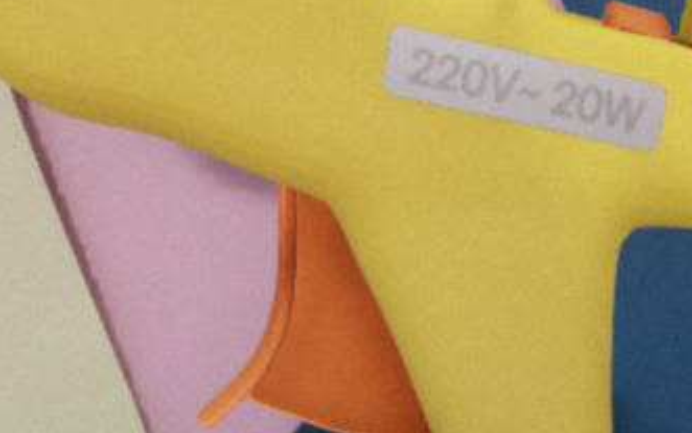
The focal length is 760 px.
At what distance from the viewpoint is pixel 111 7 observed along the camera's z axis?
0.08 meters

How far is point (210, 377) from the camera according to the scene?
183mm

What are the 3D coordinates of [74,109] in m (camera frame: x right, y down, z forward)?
(-0.029, -0.012, 0.092)

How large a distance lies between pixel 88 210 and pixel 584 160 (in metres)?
0.12

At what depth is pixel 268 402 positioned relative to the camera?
0.10 meters

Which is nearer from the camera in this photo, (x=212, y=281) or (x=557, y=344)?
(x=557, y=344)

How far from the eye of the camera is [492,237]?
3.20 inches

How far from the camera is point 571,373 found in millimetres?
84

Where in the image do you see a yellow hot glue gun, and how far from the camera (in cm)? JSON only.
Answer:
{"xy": [389, 67], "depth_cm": 7.7}

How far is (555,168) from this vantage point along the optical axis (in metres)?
0.08

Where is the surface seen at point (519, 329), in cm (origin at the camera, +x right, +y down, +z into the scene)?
(1.9, 1.3, 8.3)

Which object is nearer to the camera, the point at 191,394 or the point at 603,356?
the point at 603,356

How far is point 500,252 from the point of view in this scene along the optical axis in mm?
81

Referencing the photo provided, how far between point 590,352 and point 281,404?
0.04m

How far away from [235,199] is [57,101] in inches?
3.16

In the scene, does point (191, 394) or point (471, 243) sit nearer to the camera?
point (471, 243)

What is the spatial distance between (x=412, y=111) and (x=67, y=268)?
113 mm

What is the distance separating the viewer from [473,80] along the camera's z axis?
0.247ft
